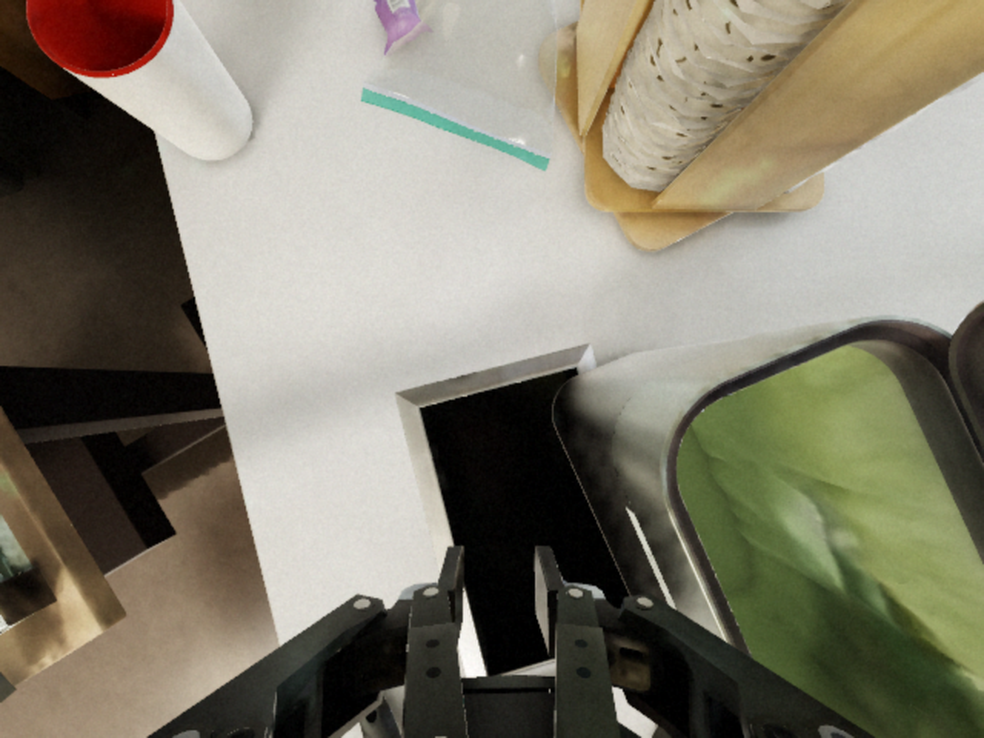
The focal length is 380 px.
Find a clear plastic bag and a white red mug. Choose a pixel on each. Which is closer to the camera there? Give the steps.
Clear plastic bag: pixel (512, 49), depth ≈ 32.5 cm
White red mug: pixel (176, 59), depth ≈ 25.5 cm
Compare the depths: 25.5 < 32.5
Closer to the camera: white red mug
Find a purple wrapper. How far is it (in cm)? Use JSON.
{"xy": [395, 11], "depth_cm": 34.3}
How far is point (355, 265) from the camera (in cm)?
35.2
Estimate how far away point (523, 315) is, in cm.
35.7
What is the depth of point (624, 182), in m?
0.34
